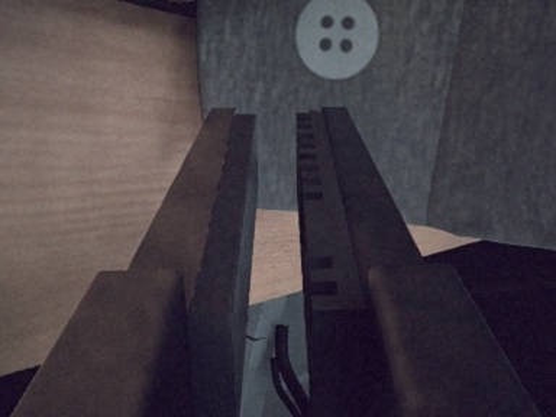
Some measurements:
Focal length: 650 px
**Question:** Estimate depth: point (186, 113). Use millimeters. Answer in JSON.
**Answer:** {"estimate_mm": 157}

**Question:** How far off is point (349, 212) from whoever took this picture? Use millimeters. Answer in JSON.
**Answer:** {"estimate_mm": 61}

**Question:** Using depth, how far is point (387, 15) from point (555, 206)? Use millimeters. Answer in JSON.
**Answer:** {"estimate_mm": 50}

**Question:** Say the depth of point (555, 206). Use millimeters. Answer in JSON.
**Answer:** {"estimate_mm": 118}

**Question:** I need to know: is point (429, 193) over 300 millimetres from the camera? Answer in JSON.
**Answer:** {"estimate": false}

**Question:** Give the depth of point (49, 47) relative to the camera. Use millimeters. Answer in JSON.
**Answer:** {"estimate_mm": 126}

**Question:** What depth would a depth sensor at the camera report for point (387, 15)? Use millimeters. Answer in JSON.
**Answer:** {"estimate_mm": 131}

